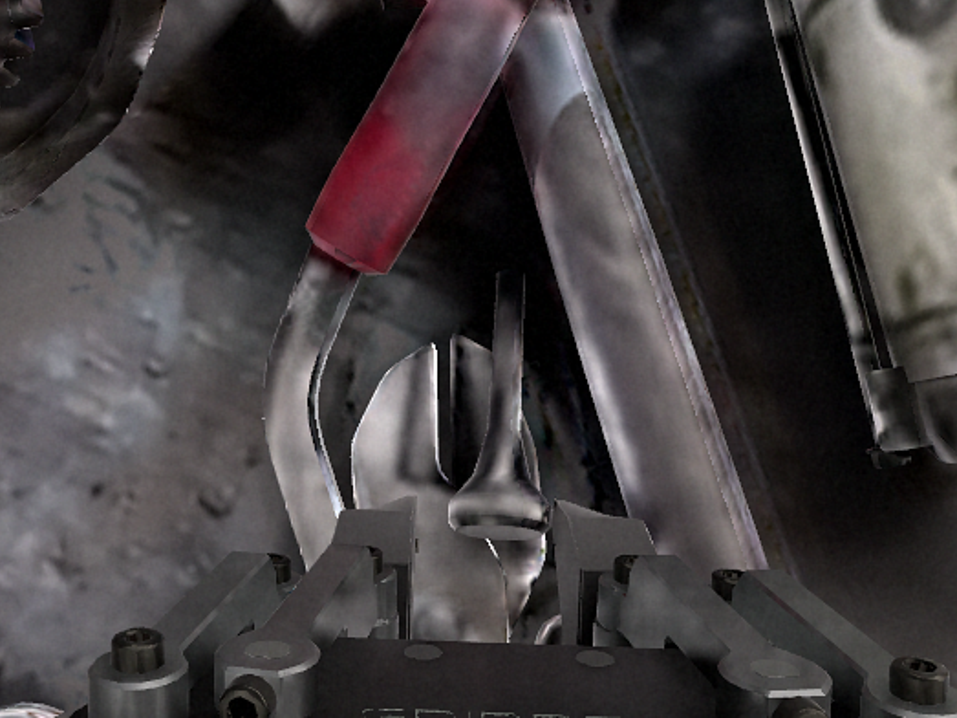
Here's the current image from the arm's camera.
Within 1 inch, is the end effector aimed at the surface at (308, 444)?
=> No.
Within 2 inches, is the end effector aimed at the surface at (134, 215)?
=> No.
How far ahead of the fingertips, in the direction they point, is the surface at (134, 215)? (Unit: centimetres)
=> 5.0 centimetres.
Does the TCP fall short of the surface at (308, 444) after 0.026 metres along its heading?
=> No.
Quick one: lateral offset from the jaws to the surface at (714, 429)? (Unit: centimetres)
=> Right: 4.7 centimetres.
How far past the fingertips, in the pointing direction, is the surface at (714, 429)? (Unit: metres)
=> 0.010 metres.
